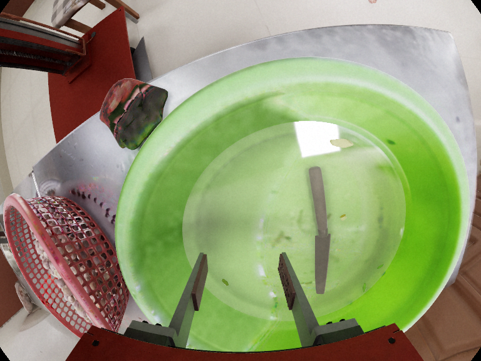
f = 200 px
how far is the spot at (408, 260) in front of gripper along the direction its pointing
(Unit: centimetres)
1.7 centimetres
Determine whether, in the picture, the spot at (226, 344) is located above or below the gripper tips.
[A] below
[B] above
A
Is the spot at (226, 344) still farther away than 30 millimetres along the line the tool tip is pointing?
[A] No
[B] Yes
A
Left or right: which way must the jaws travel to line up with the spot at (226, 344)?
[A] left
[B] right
A
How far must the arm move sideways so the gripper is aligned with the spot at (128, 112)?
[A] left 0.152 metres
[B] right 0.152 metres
A
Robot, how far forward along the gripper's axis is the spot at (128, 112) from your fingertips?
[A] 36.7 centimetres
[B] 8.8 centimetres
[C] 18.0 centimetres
B
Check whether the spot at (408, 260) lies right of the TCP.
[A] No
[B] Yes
B
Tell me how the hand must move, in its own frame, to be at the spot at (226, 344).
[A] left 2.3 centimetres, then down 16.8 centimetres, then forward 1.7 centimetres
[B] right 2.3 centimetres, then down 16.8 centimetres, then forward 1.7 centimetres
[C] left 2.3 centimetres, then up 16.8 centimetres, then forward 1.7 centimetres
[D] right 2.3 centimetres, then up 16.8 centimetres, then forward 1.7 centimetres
A
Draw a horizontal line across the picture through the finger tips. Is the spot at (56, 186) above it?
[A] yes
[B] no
A
